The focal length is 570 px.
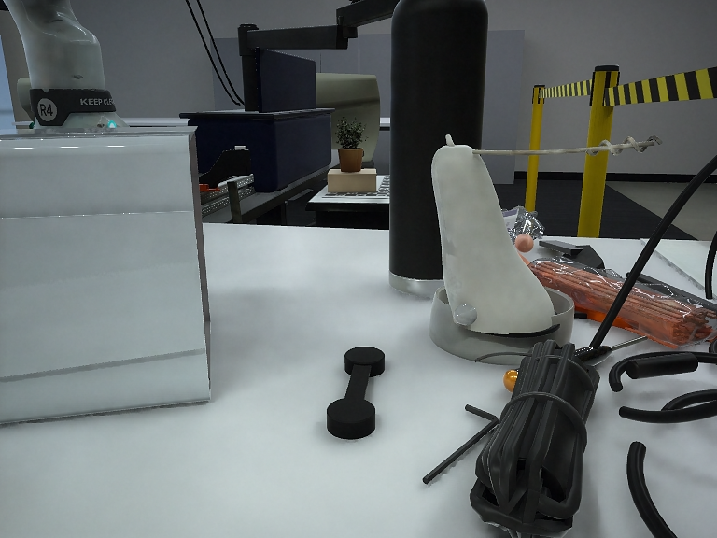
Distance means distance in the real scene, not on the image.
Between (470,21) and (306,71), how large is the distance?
981 mm

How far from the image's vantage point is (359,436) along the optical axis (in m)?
0.269

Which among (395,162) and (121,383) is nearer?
(121,383)

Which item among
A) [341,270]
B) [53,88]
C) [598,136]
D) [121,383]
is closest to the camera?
[121,383]

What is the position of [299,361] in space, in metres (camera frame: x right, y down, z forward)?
(-0.037, 0.057, 0.352)

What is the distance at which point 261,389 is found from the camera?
31.6 cm

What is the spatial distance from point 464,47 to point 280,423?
289 millimetres

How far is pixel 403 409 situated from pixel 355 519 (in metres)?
0.085

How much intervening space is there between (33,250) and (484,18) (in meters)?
0.332

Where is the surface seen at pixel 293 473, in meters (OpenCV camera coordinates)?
(-0.028, 0.088, 0.245)

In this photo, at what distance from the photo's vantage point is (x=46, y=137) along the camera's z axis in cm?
26.9

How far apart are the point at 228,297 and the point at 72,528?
10.37 inches

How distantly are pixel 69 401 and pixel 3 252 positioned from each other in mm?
80

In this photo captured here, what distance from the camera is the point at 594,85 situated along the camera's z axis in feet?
5.460

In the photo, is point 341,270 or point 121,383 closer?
point 121,383

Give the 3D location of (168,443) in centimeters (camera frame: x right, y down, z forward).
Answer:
(-8.9, 8.2, 26.7)

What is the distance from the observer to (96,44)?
91.7cm

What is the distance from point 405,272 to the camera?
46.2cm

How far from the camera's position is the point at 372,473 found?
24.5 cm

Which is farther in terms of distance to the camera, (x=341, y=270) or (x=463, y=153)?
(x=341, y=270)

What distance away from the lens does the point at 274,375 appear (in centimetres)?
33.3

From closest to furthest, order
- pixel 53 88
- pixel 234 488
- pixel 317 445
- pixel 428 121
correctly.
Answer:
pixel 234 488
pixel 317 445
pixel 428 121
pixel 53 88

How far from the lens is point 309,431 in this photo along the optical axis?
0.277m
